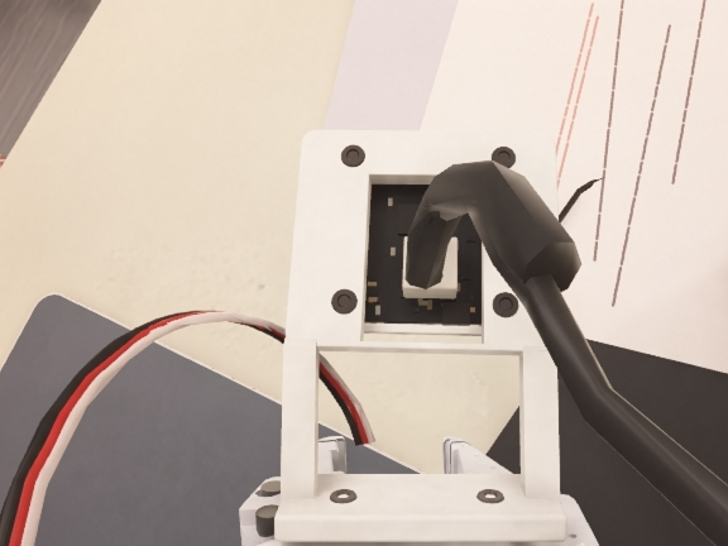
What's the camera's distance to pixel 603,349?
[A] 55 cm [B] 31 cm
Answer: [B] 31 cm
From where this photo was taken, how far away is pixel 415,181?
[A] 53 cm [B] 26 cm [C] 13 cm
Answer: [C] 13 cm
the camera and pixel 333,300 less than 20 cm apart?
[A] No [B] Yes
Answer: [B] Yes
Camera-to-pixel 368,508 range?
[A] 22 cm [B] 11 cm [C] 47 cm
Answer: [B] 11 cm
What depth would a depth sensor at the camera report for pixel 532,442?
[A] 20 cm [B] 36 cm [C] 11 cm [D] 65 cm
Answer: [C] 11 cm
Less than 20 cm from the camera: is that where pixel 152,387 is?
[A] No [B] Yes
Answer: [A] No
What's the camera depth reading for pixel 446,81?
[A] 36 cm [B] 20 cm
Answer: [A] 36 cm
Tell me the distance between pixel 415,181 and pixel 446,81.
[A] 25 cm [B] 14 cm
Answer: [A] 25 cm
